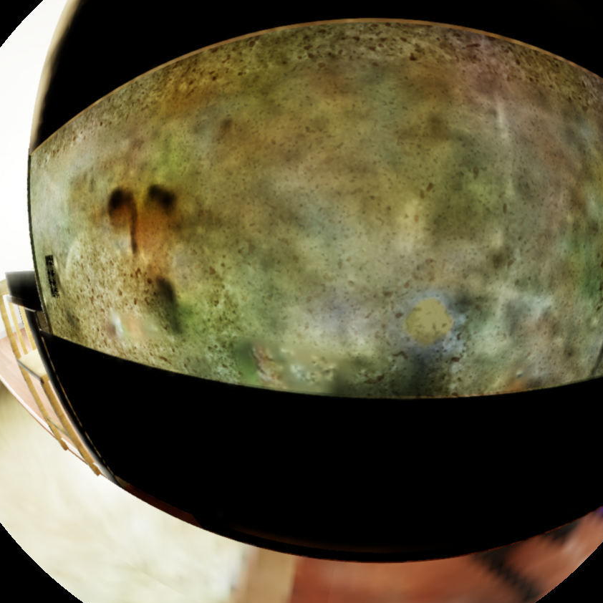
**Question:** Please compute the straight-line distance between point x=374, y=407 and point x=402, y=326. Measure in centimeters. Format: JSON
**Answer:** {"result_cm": 14.3}

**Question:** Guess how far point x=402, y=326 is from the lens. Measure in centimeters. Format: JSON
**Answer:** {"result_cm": 35.9}

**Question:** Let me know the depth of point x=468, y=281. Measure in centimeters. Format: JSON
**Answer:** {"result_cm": 31.6}

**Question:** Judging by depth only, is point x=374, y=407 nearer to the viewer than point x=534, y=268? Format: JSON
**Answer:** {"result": false}

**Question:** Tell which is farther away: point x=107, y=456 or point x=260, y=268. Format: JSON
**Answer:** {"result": "point x=107, y=456"}

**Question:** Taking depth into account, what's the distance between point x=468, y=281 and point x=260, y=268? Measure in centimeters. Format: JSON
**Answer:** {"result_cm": 29.3}

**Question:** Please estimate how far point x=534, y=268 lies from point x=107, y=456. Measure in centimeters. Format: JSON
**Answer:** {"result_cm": 148.2}

